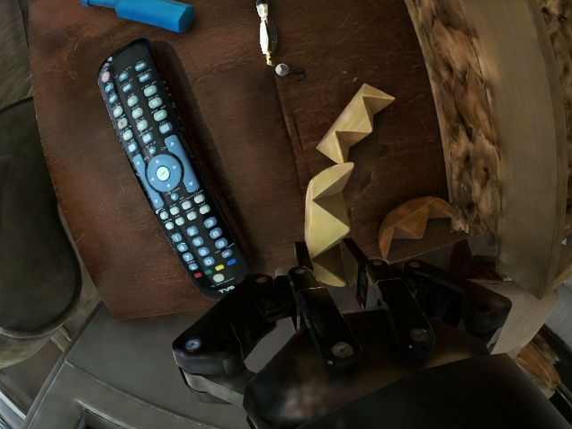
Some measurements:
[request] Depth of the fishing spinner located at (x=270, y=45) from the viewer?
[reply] about 16.2 centimeters
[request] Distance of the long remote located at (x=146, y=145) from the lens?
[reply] about 15.8 centimeters
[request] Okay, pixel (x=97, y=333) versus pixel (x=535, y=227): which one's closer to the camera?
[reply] pixel (x=535, y=227)
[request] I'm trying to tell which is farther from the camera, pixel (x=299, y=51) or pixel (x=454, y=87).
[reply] pixel (x=299, y=51)
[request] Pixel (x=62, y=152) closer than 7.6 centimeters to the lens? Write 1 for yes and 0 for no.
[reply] 0
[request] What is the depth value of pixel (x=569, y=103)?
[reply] about 15.3 centimeters
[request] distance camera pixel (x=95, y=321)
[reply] about 22.9 centimeters
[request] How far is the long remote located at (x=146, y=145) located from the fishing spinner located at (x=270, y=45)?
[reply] about 10.9 centimeters
